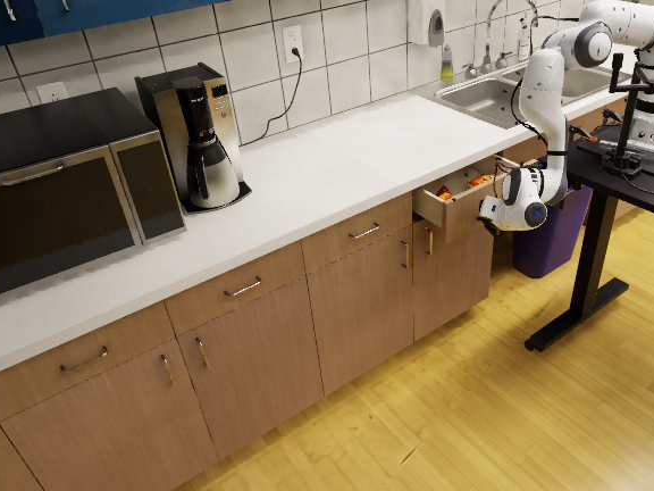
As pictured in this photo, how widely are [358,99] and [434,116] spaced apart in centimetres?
33.4

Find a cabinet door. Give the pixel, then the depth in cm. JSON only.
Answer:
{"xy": [250, 388], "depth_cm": 184.3}

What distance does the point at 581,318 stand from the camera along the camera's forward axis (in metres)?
2.26

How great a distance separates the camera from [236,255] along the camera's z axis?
60.54 inches

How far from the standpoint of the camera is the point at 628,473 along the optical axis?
1795 mm

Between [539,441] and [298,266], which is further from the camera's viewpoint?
[539,441]

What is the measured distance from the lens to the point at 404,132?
6.857 ft

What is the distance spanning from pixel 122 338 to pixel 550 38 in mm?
1420

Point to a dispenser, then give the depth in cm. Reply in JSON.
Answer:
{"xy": [435, 22], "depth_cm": 222.6}

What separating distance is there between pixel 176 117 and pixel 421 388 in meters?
1.34

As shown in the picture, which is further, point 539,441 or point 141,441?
point 539,441

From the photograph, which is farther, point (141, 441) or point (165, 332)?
point (141, 441)

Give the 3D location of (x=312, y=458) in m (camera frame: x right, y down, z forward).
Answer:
(-0.048, 0.749, 1.985)

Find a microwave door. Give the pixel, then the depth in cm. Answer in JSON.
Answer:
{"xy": [83, 219], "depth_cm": 145.1}

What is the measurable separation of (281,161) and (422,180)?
505 millimetres

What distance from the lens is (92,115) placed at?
1.57 meters

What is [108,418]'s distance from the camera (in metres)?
1.58

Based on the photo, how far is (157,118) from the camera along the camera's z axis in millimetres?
1632

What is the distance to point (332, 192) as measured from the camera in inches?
69.57

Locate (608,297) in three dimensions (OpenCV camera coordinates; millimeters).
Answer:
(1218, 224, 2347)
